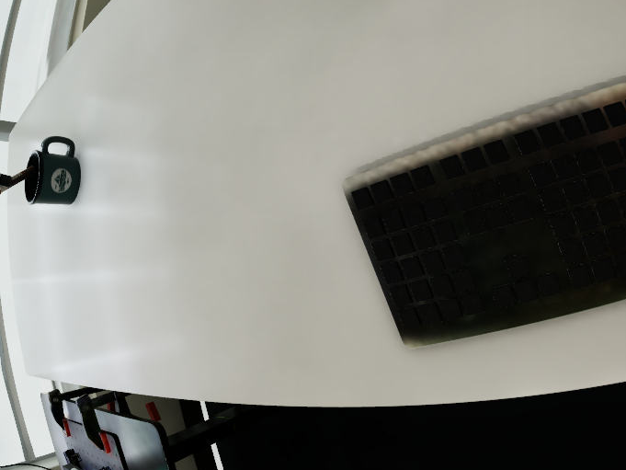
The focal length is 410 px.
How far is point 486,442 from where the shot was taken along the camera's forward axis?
3.519 feet

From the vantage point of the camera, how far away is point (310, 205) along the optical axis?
16.68 inches

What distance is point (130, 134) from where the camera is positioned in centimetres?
62.4

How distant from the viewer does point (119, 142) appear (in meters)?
0.644

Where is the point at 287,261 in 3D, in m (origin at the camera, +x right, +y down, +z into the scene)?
(-0.028, 0.028, 0.439)

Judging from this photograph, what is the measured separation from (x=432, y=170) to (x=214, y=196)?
11.13 inches

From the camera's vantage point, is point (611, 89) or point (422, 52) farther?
point (422, 52)

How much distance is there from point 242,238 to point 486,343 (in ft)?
0.956

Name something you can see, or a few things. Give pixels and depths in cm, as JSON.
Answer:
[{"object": "dark teal mug", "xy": [43, 188], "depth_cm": 66.0}]

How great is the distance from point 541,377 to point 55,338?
96.7 centimetres

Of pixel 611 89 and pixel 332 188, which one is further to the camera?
pixel 332 188

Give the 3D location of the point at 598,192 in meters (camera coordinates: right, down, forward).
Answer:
(0.213, -0.034, 0.254)

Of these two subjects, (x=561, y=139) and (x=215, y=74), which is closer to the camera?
(x=561, y=139)

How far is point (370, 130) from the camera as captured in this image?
38.7 cm

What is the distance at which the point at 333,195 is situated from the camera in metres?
0.409

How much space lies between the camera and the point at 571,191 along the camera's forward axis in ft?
0.872

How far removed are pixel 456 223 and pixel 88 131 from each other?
0.718 metres

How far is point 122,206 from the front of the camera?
62.8 cm
